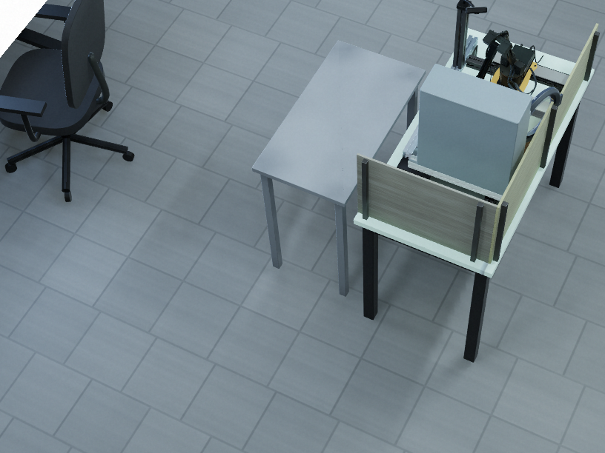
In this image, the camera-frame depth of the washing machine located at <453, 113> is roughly 407 centimeters.
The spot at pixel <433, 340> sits 500 centimeters from the camera.
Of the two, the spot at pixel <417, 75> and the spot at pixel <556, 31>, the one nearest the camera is the spot at pixel <417, 75>.
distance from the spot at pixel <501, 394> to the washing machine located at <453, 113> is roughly 139 centimeters
